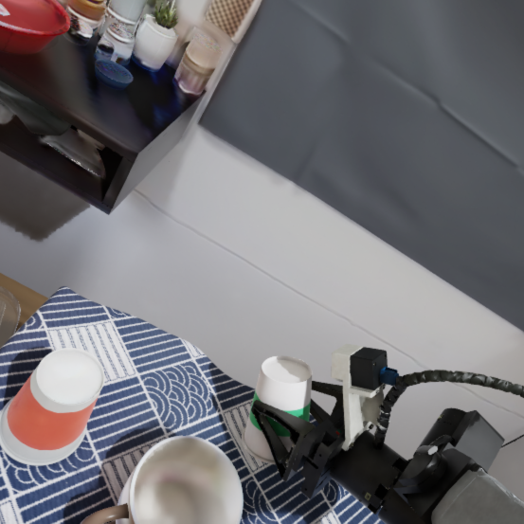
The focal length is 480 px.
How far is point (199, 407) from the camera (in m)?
0.55
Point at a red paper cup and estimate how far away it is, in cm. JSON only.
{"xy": [59, 388], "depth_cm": 39.4}
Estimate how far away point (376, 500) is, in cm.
43.0
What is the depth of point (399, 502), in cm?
42.1
